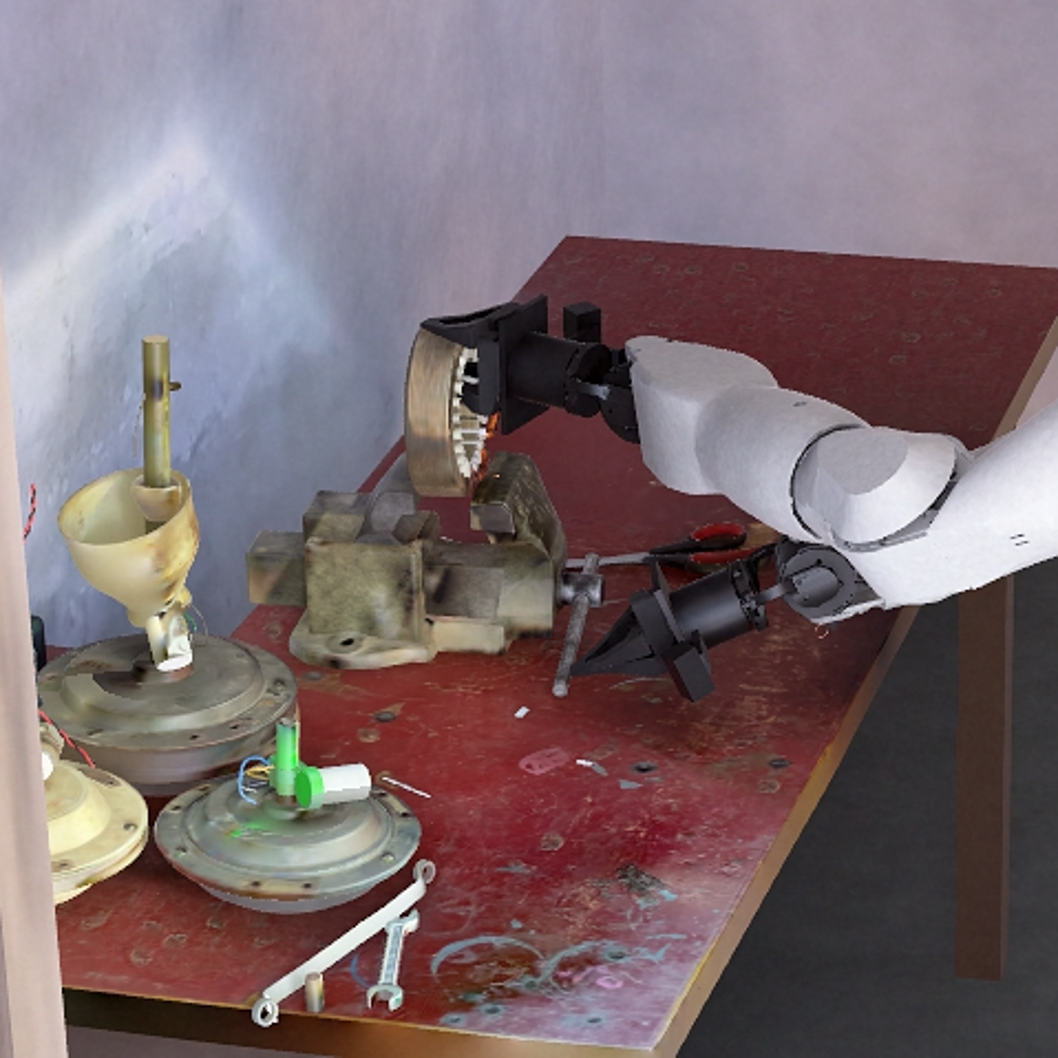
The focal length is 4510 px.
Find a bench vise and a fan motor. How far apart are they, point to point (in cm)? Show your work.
Bench vise: pixel (343, 573), depth ≈ 385.1 cm
Fan motor: pixel (120, 526), depth ≈ 365.5 cm
Difference in the image plane ≈ 17.5 cm
Depth difference = 385.1 - 365.5 = 19.6 cm
Straight-line distance = √(difference in the image plane² + depth difference²) = √(17.5² + 19.6²) = 26.3 cm
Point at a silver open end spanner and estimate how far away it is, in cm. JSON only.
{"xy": [392, 995], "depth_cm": 334.8}
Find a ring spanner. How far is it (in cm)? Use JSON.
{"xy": [343, 942], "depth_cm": 340.7}
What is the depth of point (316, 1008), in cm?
333.8
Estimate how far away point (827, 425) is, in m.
3.392
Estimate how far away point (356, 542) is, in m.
3.845
